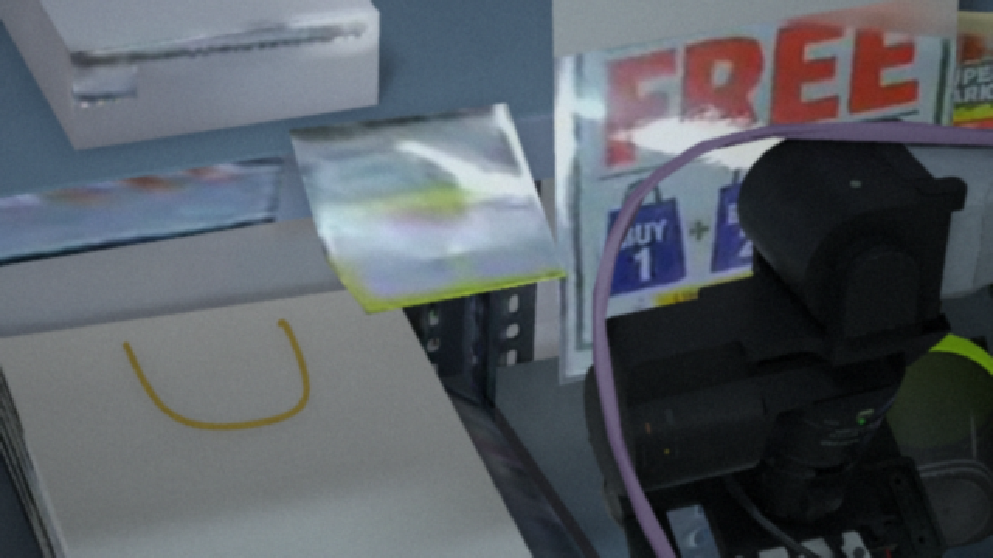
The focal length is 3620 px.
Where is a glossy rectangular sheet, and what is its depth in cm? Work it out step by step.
Pixel: (441, 171)
Edges: (315, 224), (533, 182)
Size in the image = √((533 − 315)² + (224 − 182)²) = 222 px
Real size ≈ 10.4 cm
Depth = focal length × real size / size in the image = 3620 × 10.4 / 222 = 169.6 cm
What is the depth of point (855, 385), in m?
1.49
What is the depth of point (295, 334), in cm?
209.2
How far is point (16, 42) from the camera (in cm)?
167.9
